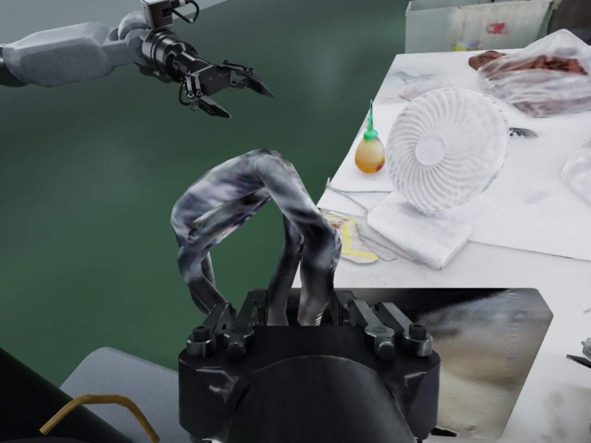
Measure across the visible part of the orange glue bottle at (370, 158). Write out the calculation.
Physical size ~ 6.6 cm
Edges: (370, 140), (370, 173)
Apparent size = 173 - 140 = 33 px
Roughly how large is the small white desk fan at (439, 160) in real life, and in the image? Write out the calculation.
Physical size ~ 22.5 cm
Edges: (399, 246), (473, 90)
Apparent size = sqrt((473 - 399)**2 + (246 - 90)**2) = 173 px
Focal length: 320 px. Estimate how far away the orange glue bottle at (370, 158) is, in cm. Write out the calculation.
Depth = focal length * physical size / apparent size = 320 * 6.6 / 33 = 64.0 cm
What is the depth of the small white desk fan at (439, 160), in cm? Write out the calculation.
Depth = focal length * physical size / apparent size = 320 * 22.5 / 173 = 41.6 cm
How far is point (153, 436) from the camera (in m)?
0.06
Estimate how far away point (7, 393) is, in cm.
47.0
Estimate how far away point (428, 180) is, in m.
0.43
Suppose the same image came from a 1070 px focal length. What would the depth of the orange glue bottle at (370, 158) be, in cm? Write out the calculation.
Depth = focal length * physical size / apparent size = 1070 * 6.6 / 33 = 214.0 cm
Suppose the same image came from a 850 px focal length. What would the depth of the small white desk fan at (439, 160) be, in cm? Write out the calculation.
Depth = focal length * physical size / apparent size = 850 * 22.5 / 173 = 110.5 cm
